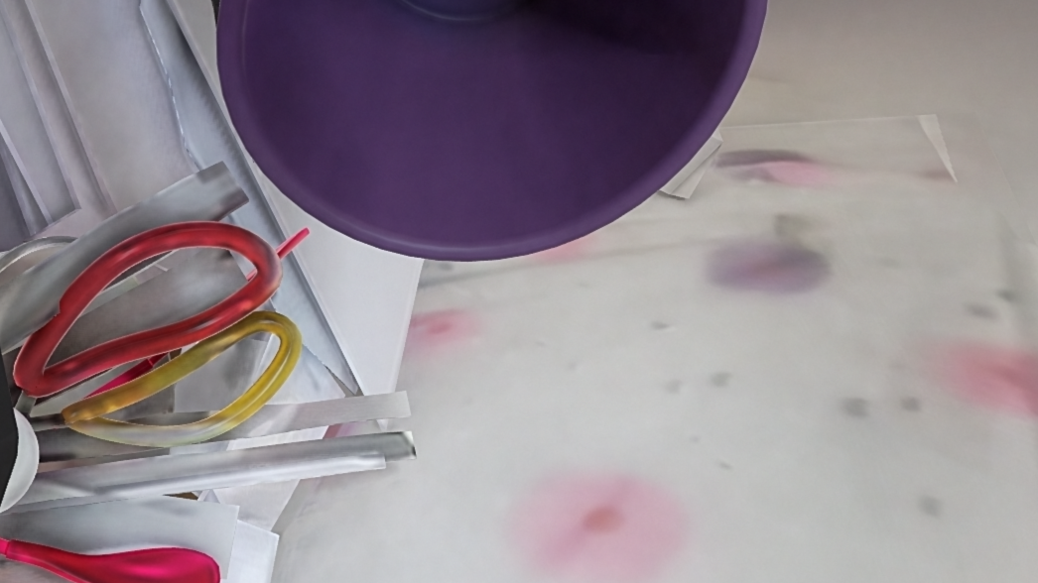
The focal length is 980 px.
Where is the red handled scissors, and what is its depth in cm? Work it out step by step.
Pixel: (213, 335)
Endpoints: (14, 379), (267, 310)
Size in the image = sqrt((267 - 14)**2 + (379 - 310)**2) = 262 px
Actual size ~ 9.2 cm
Depth = focal length * actual size / size in the image = 980 * 9.2 / 262 = 34.4 cm
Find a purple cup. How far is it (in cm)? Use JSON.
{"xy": [530, 3], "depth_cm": 17.5}
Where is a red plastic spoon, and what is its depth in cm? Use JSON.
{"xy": [159, 573], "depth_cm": 33.3}
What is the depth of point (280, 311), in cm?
52.9
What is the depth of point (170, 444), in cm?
35.6
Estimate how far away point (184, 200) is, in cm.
33.7
